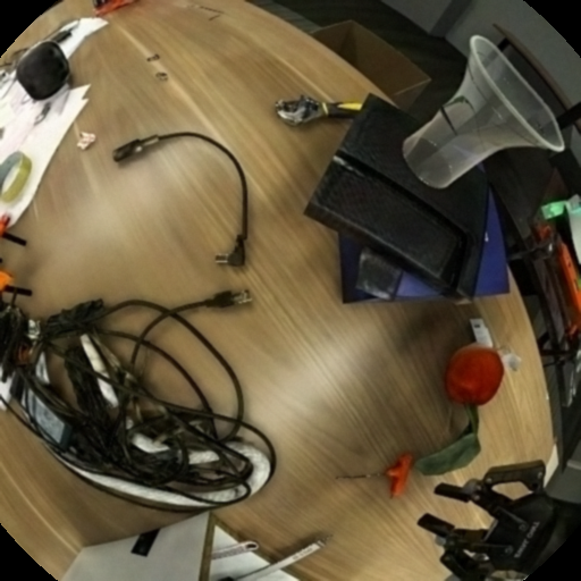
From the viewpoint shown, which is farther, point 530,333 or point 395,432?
point 530,333

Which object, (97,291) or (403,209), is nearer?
(403,209)

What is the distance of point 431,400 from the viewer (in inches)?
10.54

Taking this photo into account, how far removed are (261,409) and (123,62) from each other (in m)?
0.59

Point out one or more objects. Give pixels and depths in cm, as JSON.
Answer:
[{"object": "clear cup", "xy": [479, 106], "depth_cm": 8.2}, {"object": "black rectangular slab", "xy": [381, 187], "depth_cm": 16.9}]

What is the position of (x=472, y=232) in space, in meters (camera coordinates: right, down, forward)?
(0.159, -0.051, 0.180)

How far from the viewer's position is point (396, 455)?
9.96 inches

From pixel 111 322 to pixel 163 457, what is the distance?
14.9 centimetres

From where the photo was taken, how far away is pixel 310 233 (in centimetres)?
26.6

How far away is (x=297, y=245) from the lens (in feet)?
0.86

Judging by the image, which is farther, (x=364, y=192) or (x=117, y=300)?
(x=117, y=300)

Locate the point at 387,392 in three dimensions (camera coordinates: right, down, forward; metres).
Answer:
(0.109, 0.114, 0.260)

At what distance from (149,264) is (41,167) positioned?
0.27 metres

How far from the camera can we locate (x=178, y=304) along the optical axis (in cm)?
23.7

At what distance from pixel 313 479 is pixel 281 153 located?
37.8cm

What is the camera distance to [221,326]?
0.24m

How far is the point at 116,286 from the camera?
0.23 metres

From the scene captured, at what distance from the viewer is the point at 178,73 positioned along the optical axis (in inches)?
10.49
